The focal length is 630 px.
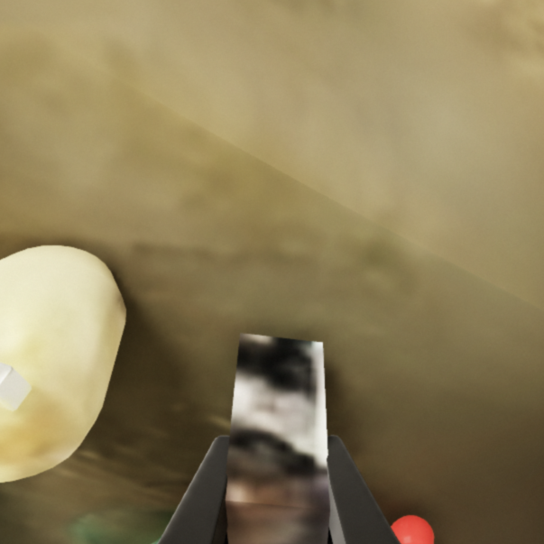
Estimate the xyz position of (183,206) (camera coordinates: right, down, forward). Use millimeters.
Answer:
(-16, -12, 118)

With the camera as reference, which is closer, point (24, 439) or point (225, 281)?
point (24, 439)

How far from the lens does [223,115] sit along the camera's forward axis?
11.8 cm

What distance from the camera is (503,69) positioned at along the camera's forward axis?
0.498 ft

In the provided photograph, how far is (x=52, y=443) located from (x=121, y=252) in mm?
38

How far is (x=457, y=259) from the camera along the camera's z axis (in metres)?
0.134

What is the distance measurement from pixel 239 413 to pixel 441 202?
6.1cm

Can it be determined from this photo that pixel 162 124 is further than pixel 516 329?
No

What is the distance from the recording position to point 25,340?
0.098 meters

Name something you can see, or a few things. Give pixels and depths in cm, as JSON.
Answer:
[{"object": "small rectangular block", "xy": [279, 447], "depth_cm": 11.0}, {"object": "cream rounded knob", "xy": [28, 323], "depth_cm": 10.1}]

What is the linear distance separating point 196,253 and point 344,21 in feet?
0.192

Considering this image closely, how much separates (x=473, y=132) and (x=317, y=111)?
0.040 metres

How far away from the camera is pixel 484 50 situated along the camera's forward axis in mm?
151

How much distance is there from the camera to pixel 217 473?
0.105 m

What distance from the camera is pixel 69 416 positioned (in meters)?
0.101

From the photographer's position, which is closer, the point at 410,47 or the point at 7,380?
the point at 7,380

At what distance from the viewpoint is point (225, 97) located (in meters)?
0.118

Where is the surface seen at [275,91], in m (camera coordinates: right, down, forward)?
(0.001, -0.034, 0.123)
